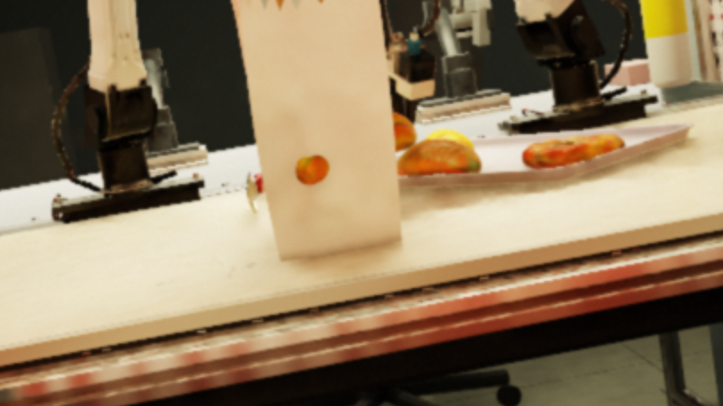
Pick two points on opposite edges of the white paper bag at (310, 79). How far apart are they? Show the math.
True size ≈ 11.8 cm
Edges: (248, 91), (388, 66)
Apparent size = √((388 − 248)² + (91 − 66)²) = 142 px
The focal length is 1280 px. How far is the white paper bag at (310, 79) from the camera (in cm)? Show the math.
Distance = focal length × true size / apparent size = 1280 × 11.8 / 142 = 106.4 cm
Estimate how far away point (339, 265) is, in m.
1.019
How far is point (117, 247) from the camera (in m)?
1.350
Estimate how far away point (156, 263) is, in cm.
119.9
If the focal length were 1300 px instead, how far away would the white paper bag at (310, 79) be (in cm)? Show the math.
Distance = focal length × true size / apparent size = 1300 × 11.8 / 142 = 108.0 cm
